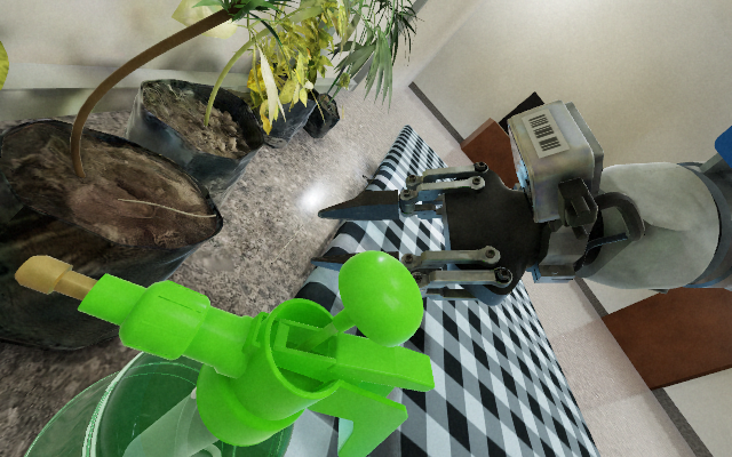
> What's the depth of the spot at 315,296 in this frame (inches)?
15.5 inches
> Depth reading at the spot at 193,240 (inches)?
9.9 inches
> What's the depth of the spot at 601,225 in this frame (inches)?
6.3 inches
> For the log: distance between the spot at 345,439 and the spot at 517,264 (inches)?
5.1 inches
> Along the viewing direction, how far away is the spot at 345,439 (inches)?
5.8 inches
